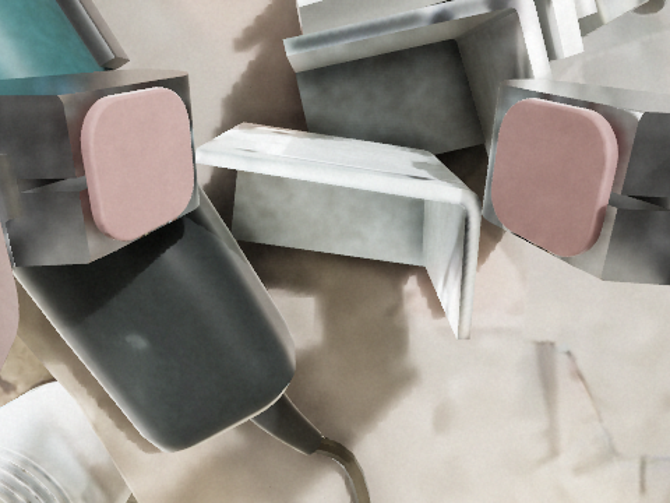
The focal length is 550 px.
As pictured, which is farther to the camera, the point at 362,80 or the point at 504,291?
the point at 504,291

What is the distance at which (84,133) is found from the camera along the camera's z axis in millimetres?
102

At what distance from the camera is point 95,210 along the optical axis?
108mm

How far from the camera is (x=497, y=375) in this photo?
0.23m

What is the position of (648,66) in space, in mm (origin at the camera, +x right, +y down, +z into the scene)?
(121, -71, 210)

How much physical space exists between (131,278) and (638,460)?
0.22 m

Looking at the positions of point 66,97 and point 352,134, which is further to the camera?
point 352,134

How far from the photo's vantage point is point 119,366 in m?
0.17

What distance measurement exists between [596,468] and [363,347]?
11.2cm

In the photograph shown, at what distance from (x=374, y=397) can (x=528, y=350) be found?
0.217 feet

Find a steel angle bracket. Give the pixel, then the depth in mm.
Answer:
(341, 210), 207 mm

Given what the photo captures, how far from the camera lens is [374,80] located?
200 millimetres

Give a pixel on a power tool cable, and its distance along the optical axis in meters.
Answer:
(339, 453), 0.217 meters

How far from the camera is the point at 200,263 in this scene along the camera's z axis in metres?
0.17

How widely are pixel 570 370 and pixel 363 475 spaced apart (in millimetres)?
96

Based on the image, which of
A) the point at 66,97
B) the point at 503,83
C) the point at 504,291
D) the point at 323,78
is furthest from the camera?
the point at 504,291

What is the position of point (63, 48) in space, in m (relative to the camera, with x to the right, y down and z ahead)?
(-0.075, -0.056, 0.152)

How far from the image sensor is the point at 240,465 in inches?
9.17

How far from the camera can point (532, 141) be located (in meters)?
0.12
